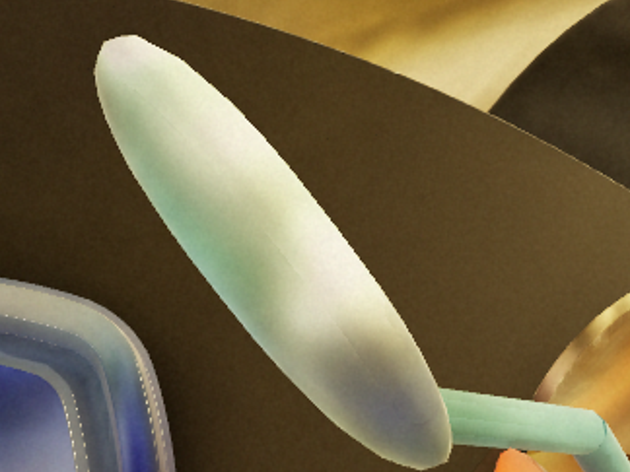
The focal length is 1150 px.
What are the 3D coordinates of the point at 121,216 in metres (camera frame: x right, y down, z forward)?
(-0.066, -0.007, 0.407)

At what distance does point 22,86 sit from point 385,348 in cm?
29.6

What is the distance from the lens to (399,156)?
0.42 metres

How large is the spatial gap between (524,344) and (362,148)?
0.09 metres

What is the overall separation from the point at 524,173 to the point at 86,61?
165 millimetres

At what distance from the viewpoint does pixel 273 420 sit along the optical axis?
1.249ft

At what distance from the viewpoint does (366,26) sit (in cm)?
136.2

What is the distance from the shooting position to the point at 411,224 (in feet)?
1.36

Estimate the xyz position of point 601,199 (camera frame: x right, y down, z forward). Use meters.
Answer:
(0.107, -0.014, 0.424)

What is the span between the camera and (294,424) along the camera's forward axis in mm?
381

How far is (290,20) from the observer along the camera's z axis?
1.36 m

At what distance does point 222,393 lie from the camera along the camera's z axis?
1.258 feet

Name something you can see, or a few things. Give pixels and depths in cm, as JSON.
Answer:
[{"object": "teal utensil", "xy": [312, 298], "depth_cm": 15.9}]

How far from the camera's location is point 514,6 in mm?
1391
